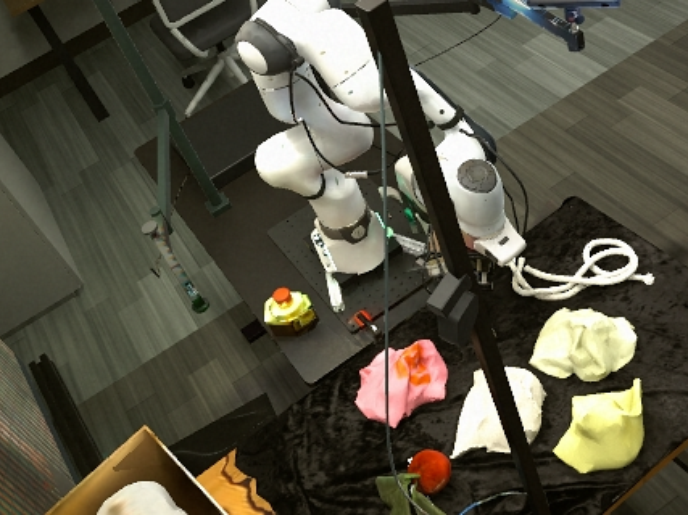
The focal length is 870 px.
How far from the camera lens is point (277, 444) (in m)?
1.765

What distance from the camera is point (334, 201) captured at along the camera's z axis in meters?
1.869

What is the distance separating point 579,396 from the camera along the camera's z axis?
5.254 feet

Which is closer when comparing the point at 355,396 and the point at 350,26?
the point at 350,26

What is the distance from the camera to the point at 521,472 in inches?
52.11

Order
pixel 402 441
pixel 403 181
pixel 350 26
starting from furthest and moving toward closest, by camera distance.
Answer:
pixel 403 181
pixel 402 441
pixel 350 26

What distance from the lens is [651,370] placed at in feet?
5.291

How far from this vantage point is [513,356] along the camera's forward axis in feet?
5.683

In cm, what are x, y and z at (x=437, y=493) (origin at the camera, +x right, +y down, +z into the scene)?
(17.1, 43.1, 158.2)

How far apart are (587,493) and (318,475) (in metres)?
0.512

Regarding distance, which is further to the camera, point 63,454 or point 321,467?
point 63,454

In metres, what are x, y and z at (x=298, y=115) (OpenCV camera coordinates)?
(-0.088, -0.279, 1.706)

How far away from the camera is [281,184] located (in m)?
1.817

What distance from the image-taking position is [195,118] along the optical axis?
267.3 centimetres

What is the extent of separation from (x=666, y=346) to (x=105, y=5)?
140.2 centimetres

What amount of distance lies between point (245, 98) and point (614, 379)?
4.911ft

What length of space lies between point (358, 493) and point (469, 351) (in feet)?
1.208
